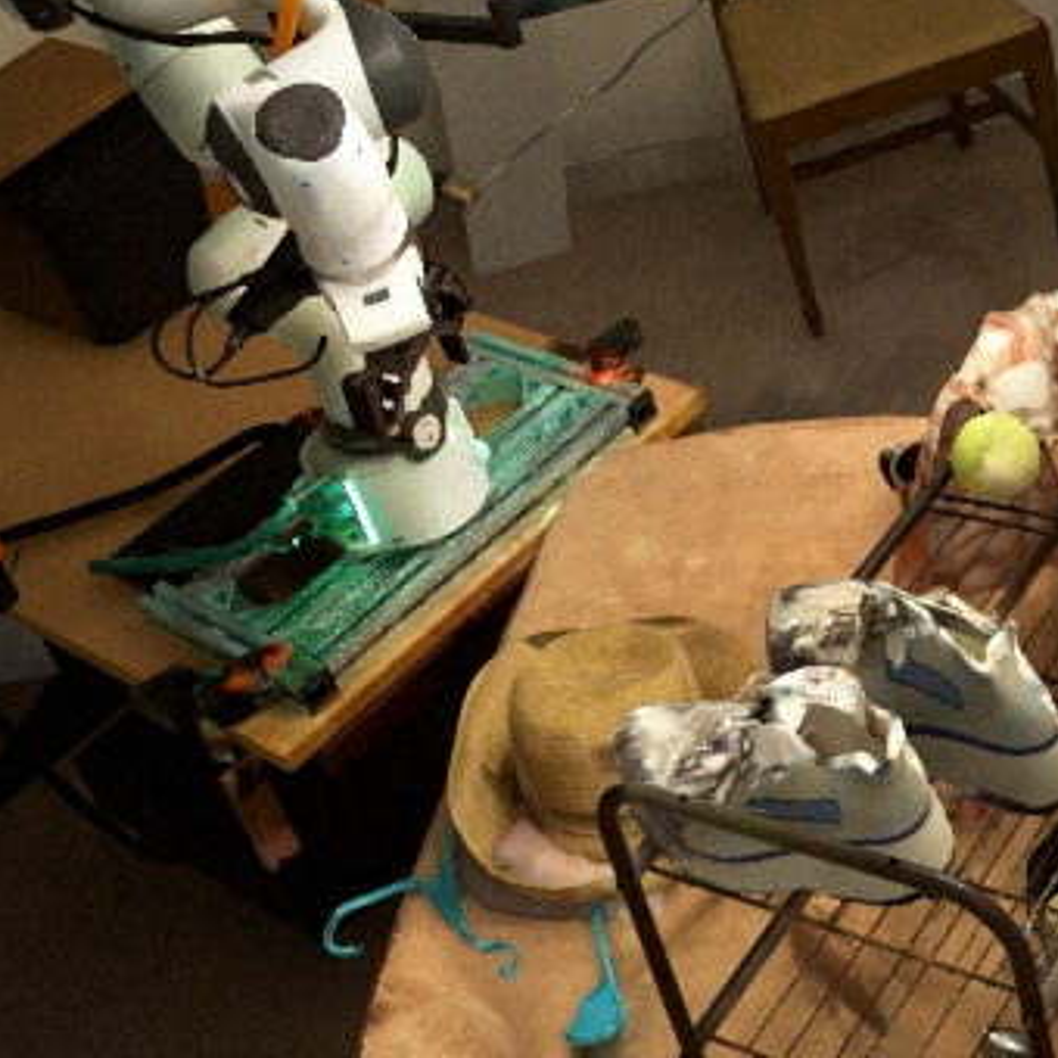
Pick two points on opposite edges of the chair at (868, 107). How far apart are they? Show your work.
Actual span ≈ 49.8 cm
Opposite edges: (749, 149), (1051, 45)
Span in pixels = √((1051 - 749)² + (149 - 45)²) = 319 px
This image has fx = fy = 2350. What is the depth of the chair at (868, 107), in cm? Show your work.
Distance from the camera = focal length · actual span / span in pixels = 2350 · 49.8 / 319 = 366.9 cm
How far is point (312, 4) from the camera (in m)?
1.877
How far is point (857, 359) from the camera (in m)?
3.799
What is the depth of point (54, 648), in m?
3.416
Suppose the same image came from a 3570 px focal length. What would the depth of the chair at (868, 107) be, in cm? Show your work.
Distance from the camera = focal length · actual span / span in pixels = 3570 · 49.8 / 319 = 557.3 cm
